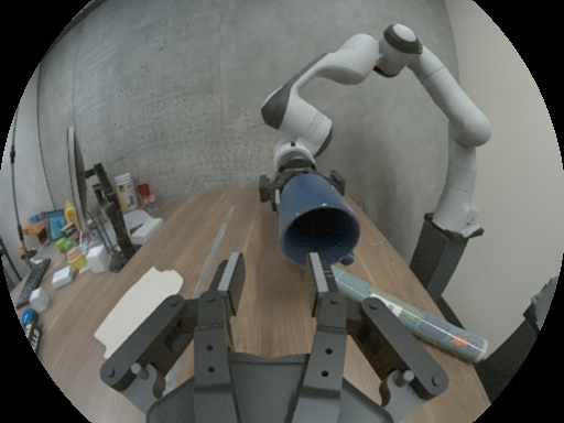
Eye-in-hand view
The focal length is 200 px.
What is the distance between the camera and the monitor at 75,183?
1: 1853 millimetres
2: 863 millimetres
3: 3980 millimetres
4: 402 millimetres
4
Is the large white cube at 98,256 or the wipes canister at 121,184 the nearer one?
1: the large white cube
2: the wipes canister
1
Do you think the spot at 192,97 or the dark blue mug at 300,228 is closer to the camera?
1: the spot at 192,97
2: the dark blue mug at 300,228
2
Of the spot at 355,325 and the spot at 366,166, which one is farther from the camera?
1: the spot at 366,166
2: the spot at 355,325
1
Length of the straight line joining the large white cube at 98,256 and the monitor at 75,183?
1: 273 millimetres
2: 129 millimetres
1
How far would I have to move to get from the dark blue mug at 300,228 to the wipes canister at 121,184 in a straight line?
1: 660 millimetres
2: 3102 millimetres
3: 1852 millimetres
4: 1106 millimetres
4
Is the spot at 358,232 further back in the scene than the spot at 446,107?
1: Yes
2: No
2
